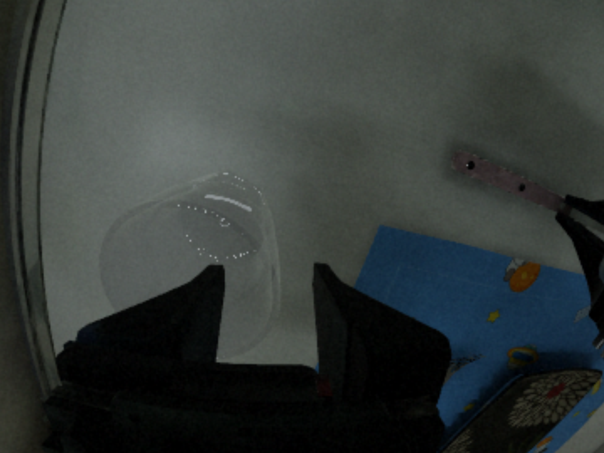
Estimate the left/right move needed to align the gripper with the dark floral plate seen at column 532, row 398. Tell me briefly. Looks like 304 millimetres right.
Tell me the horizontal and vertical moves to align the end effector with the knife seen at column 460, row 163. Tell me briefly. Shift 114 millimetres right and 59 millimetres up.
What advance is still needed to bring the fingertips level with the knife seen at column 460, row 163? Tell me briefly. Approx. 42 millimetres.
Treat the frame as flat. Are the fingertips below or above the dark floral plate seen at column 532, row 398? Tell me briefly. The fingertips appear above the dark floral plate seen at column 532, row 398 in the frame.
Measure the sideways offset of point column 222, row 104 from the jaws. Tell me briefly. I'd say 31 millimetres left.
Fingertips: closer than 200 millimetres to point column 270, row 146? Yes.
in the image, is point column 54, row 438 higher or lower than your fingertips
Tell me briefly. Point column 54, row 438 is lower in the image.
